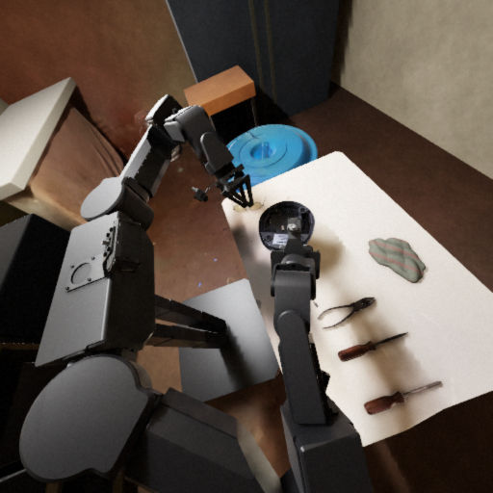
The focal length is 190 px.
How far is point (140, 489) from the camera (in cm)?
111.3
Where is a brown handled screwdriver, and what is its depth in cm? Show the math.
Location: (397, 399)
Endpoints: (364, 410), (441, 382)
Size in the image = sqrt((441 - 364)^2 + (410 - 382)^2) = 82 px
True size ≈ 19.2 cm
Depth = focal length * true size / size in the image = 190 * 19.2 / 82 = 44.5 cm
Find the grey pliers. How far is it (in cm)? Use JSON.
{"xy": [360, 303], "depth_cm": 55.4}
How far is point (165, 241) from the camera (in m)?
2.010
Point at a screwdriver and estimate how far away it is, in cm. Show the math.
Location: (347, 353)
Endpoints: (339, 357), (403, 335)
Size in the image = sqrt((403 - 339)^2 + (357 - 335)^2) = 68 px
True size ≈ 18.0 cm
Depth = focal length * true size / size in the image = 190 * 18.0 / 68 = 50.3 cm
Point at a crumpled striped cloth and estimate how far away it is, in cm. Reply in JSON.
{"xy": [388, 254], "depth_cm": 58.9}
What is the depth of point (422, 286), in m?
0.548
